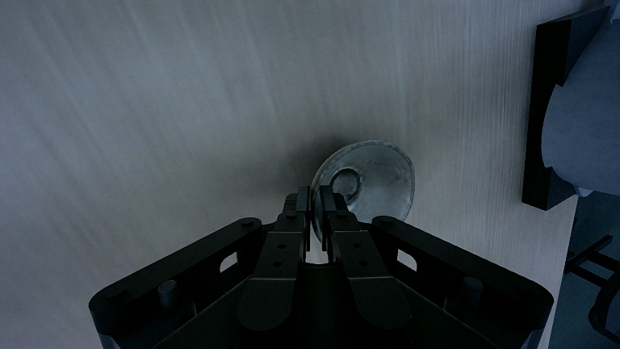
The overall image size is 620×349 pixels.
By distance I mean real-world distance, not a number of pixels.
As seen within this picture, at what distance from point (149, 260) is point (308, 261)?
10.6 cm

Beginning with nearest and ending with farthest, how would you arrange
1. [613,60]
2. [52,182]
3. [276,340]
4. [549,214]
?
1. [276,340]
2. [52,182]
3. [613,60]
4. [549,214]

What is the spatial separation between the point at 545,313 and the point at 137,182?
0.17 m

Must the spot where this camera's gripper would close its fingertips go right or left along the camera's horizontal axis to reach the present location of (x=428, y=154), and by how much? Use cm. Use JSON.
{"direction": "right", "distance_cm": 9.3}

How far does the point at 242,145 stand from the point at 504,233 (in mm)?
300

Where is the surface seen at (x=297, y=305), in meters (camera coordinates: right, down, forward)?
(-0.003, 0.035, 0.070)

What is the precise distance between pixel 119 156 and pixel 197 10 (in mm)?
83

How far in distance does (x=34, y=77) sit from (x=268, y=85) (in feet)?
0.34

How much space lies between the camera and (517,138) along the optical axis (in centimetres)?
25.0

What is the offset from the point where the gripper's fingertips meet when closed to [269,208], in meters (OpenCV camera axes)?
(-0.030, 0.005, 0.022)

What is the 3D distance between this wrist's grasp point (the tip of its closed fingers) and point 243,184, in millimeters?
47

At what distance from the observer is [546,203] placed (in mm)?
258

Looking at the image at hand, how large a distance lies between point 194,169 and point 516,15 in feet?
0.86

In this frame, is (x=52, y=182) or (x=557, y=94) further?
(x=557, y=94)

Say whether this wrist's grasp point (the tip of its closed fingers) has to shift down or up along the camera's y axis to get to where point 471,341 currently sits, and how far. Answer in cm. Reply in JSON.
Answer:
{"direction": "down", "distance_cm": 2.0}

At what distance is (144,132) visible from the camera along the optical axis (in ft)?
0.45

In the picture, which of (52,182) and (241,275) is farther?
(52,182)

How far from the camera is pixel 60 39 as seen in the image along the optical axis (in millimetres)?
115

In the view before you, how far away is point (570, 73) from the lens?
0.21m

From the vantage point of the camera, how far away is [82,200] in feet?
0.45

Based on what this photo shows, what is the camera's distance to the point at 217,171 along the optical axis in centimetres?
15.7

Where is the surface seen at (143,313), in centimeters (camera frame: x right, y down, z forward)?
(-4.7, 3.9, 7.4)

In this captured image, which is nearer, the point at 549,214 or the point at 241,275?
the point at 241,275

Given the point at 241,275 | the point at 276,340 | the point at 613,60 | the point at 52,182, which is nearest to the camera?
the point at 276,340

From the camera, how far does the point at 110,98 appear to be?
5.02 inches

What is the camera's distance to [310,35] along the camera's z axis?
15.3 centimetres

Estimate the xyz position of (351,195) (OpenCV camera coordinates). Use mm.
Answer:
(29, 15, 184)
